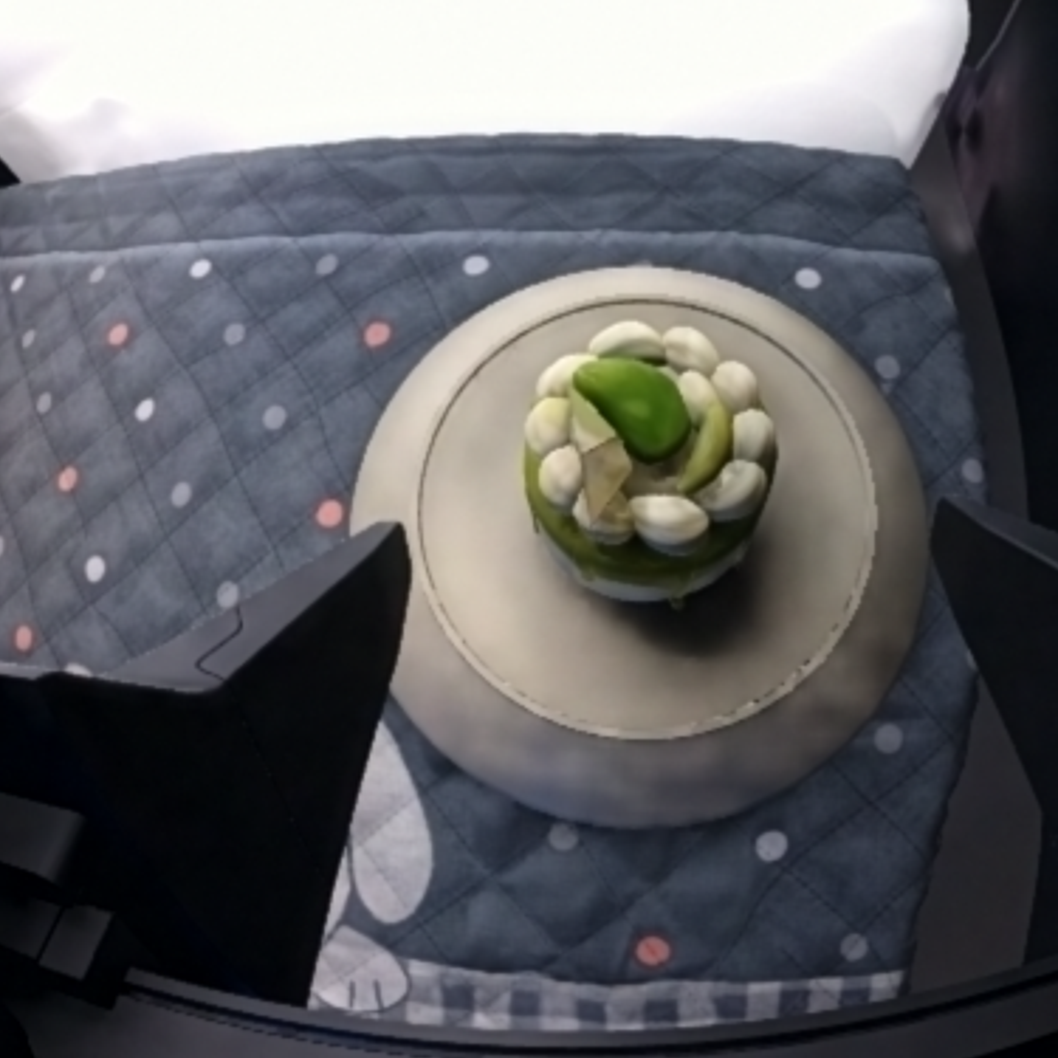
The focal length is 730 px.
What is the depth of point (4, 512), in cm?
23.7
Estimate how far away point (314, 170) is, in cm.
29.4
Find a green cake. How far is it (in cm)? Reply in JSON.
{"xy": [639, 514], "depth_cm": 16.0}
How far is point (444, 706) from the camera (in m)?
0.204
